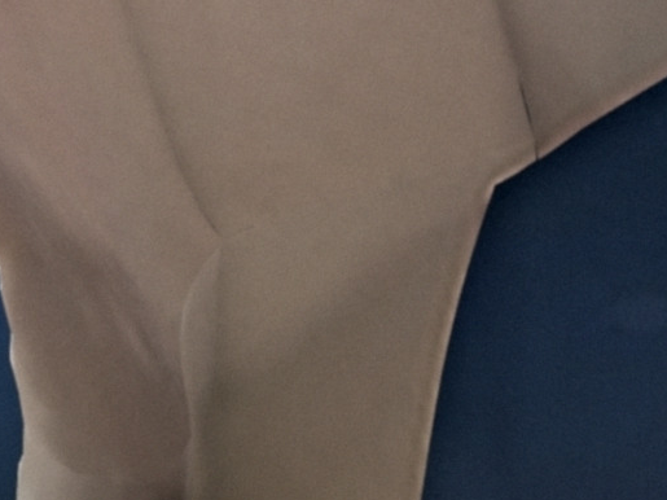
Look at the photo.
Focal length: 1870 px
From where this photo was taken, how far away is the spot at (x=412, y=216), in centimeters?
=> It's about 16.8 cm away.
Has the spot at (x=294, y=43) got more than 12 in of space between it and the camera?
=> no
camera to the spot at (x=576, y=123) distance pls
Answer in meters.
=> I'd estimate 0.175 m.
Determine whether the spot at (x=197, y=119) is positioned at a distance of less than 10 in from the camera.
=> yes
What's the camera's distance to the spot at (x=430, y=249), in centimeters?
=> Close to 17.0 cm.
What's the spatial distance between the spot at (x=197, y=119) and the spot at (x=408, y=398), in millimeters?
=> The distance is about 34 mm.
